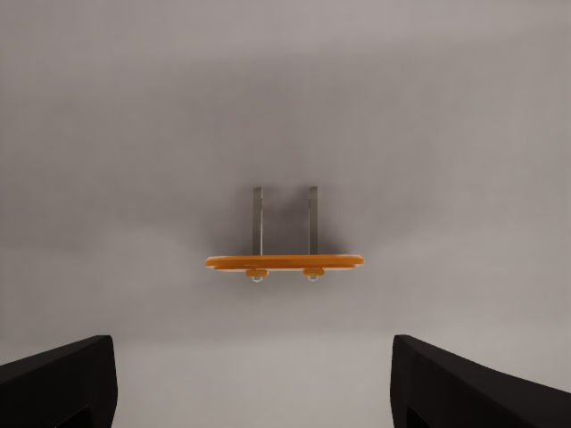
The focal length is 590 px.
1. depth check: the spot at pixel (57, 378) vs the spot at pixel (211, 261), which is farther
the spot at pixel (211, 261)
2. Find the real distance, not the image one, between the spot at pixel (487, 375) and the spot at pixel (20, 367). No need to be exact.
6 centimetres
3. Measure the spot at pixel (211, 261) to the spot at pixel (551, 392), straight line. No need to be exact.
7 centimetres
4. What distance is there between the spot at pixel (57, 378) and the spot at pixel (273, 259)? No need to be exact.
5 centimetres
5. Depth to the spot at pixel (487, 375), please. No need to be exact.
7 centimetres
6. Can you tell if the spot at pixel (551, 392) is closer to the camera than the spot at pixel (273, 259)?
yes
